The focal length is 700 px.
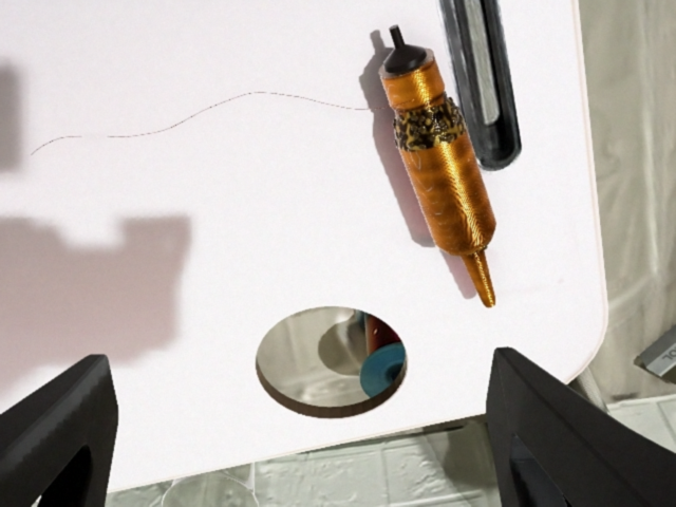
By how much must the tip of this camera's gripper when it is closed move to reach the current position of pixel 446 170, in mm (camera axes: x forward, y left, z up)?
(163, -49, 55)

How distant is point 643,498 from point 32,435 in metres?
0.07

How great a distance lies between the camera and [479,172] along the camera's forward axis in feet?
0.96

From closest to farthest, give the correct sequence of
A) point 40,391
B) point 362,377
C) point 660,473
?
point 660,473 < point 40,391 < point 362,377

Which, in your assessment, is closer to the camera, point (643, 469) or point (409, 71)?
point (643, 469)

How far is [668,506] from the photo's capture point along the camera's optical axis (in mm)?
67

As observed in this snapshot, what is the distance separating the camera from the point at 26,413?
0.09 m

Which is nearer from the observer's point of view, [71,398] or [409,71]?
[71,398]

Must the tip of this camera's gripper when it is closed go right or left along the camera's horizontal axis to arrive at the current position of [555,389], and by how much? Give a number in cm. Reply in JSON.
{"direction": "right", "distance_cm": 3.6}

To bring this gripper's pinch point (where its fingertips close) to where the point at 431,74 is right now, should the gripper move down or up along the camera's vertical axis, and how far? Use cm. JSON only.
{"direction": "up", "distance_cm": 8.9}

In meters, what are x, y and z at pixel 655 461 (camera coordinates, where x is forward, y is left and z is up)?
(0.076, -0.034, -0.022)

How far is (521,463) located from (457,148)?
0.19 meters

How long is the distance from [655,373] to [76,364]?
2.396ft

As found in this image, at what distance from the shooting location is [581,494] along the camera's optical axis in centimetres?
8.2

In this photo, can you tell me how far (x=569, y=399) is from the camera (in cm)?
9.2

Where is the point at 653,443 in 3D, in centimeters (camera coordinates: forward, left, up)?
(8.0, -3.6, -2.2)

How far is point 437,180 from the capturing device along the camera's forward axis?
0.932ft

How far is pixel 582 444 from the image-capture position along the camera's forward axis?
0.08 m

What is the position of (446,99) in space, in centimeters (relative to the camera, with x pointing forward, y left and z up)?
(27.7, -4.3, 6.1)

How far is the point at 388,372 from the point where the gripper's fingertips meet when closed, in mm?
507

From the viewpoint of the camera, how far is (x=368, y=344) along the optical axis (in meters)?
0.65

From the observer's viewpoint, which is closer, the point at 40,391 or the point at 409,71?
the point at 40,391

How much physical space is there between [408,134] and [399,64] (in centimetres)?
2.8

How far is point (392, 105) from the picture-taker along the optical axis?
0.907 feet

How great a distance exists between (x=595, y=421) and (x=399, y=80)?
0.653ft

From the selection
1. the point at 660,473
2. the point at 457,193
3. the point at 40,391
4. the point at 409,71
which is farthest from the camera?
the point at 457,193
